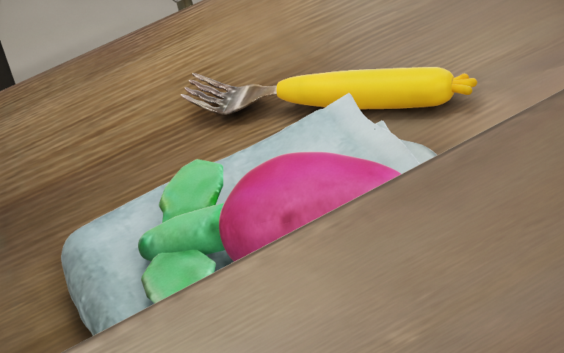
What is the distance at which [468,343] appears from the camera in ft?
1.368

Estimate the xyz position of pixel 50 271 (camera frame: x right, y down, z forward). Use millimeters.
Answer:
(-105, 43, 705)

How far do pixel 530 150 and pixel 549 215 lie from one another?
3.4cm

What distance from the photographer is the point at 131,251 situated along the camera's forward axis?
66.1 cm

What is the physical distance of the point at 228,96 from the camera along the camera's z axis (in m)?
0.790

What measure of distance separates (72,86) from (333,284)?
42.5 centimetres

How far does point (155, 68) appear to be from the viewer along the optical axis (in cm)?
84.3

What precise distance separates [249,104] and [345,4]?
0.116 m

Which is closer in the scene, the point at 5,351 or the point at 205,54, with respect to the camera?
the point at 5,351

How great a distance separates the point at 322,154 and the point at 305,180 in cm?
1.9

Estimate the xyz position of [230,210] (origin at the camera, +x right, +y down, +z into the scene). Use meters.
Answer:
(-0.021, 0.014, 0.618)

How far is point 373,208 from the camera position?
1.555 feet

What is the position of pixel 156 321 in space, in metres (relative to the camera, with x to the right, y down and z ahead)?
(-0.037, 0.042, 0.450)

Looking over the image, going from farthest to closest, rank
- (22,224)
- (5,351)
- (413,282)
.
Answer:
1. (22,224)
2. (5,351)
3. (413,282)

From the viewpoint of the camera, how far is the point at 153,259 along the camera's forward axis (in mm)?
637

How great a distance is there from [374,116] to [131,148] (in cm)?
12.4

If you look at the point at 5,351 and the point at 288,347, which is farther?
the point at 5,351

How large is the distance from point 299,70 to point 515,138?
0.330 meters

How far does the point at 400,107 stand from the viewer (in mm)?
754

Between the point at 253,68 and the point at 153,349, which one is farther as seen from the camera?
the point at 253,68

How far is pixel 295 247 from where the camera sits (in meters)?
0.465

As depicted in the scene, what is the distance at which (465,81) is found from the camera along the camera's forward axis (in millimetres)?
747

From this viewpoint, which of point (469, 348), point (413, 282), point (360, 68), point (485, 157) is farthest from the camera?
point (360, 68)
